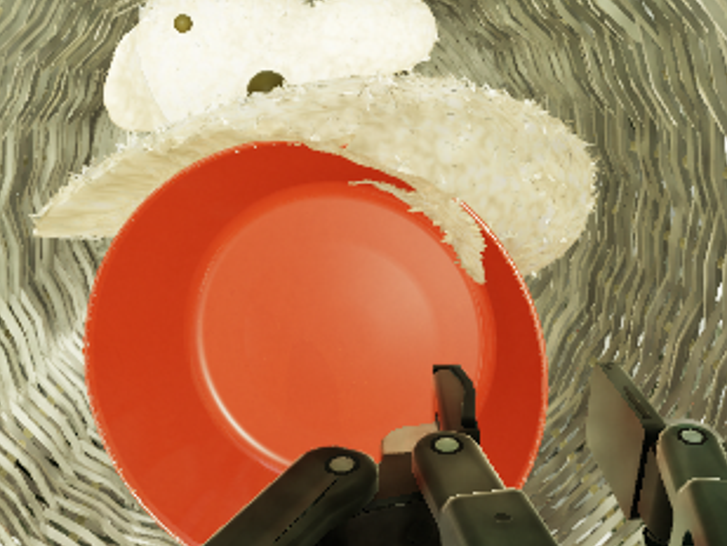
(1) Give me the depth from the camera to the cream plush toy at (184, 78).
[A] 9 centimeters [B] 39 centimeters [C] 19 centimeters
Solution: [C] 19 centimeters
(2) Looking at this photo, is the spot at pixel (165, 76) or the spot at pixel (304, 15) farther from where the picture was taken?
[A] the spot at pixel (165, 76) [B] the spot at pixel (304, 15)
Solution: [B] the spot at pixel (304, 15)
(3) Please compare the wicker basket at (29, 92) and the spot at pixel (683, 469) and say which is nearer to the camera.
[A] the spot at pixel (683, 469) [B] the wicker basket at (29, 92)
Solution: [A] the spot at pixel (683, 469)
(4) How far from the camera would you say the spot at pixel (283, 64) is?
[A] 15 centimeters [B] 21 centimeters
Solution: [B] 21 centimeters
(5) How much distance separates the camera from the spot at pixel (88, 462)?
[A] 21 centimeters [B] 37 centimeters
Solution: [A] 21 centimeters
